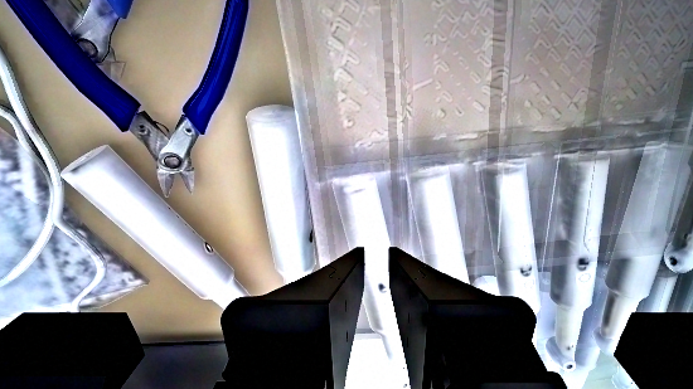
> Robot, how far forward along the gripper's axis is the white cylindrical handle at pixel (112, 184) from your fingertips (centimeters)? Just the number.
5.2
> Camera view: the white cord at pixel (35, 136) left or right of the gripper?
left
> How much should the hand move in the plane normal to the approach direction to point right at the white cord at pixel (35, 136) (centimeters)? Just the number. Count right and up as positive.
[-19.5, 4.3]
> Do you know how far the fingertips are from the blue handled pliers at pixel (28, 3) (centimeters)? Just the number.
19.3
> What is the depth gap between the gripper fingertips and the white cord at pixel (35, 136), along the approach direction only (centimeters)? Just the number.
5.7
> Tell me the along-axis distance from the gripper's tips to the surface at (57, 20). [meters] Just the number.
0.047
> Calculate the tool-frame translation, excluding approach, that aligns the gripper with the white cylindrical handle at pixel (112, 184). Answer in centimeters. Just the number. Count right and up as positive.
[-15.6, 1.5]
